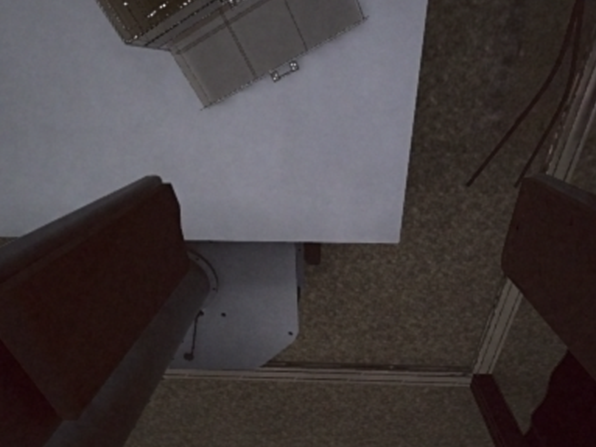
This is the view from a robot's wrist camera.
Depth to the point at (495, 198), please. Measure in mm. 1048 millimeters
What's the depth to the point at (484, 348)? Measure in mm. 1248 millimeters
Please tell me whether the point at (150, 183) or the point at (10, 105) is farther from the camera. The point at (10, 105)
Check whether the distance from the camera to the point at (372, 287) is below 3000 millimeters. Yes
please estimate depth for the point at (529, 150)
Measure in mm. 979 millimeters
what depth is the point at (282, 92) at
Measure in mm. 448 millimeters
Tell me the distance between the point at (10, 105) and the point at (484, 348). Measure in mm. 1504 millimeters
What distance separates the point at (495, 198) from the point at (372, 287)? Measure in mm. 521 millimeters
